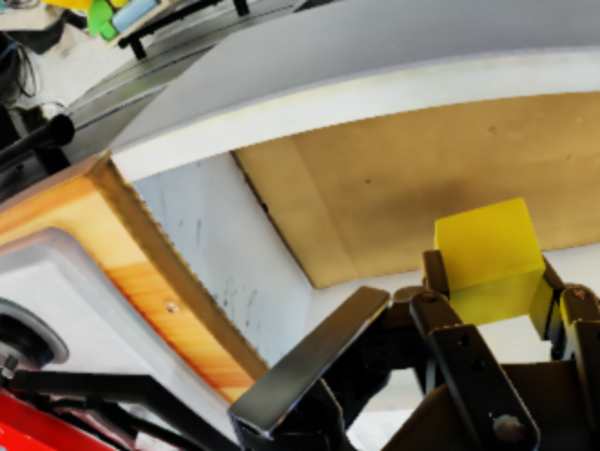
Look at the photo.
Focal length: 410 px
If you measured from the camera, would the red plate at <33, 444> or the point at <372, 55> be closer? The point at <372, 55>.
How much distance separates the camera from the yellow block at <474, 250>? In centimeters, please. Approx. 14.4 centimeters.
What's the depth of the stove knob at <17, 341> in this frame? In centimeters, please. Approx. 14.8 centimeters.
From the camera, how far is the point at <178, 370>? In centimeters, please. Approx. 17.1 centimeters.
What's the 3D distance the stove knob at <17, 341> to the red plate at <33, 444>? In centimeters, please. Approx. 22.6 centimeters.
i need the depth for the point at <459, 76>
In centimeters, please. Approx. 8.9 centimeters.
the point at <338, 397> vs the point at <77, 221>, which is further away The point at <77, 221>.
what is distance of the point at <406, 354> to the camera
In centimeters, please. Approx. 11.5 centimeters.
